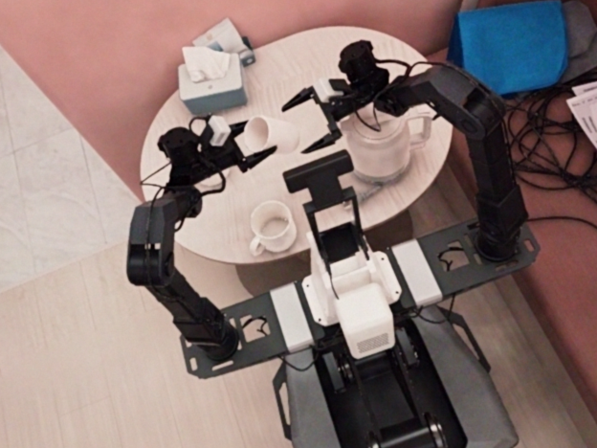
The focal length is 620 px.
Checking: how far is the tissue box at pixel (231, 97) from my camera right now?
The distance from the camera to the tissue box at pixel (231, 97) is 155 cm.
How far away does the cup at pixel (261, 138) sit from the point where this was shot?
The cup at pixel (261, 138) appears at a camera distance of 129 cm.
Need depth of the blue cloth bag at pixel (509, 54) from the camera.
The blue cloth bag at pixel (509, 54) lies at roughly 179 cm from the camera.
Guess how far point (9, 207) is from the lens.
From the lens, point (9, 207) is about 250 cm away.
